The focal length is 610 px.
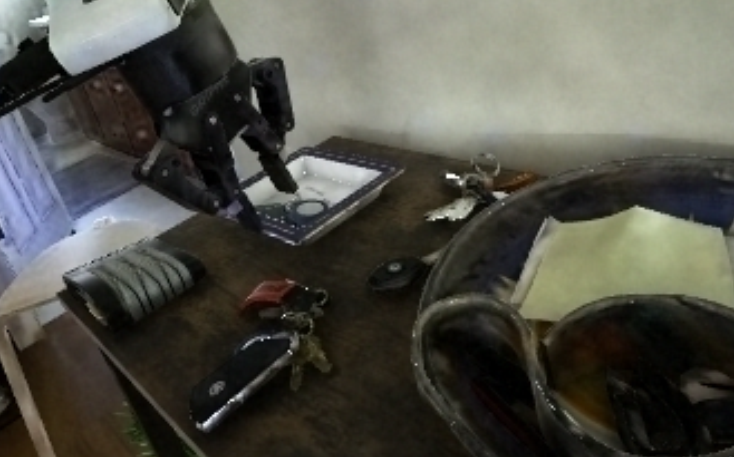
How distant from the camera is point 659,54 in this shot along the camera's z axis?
428 mm

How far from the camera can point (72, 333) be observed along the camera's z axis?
2.008m

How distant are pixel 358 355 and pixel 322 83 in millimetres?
432

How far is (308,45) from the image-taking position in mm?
734

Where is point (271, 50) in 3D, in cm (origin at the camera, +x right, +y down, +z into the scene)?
(-13.1, -25.1, 80.2)

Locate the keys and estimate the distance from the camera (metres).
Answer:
[235,380], 0.407 metres

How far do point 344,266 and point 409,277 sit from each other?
2.88 inches

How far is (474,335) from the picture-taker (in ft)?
1.206

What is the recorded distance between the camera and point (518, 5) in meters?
0.488

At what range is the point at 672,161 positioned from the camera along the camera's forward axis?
0.426 meters

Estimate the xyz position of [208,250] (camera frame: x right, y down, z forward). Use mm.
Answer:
(-151, 14, 599)

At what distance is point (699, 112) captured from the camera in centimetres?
43.2

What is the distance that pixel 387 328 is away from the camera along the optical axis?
437 millimetres
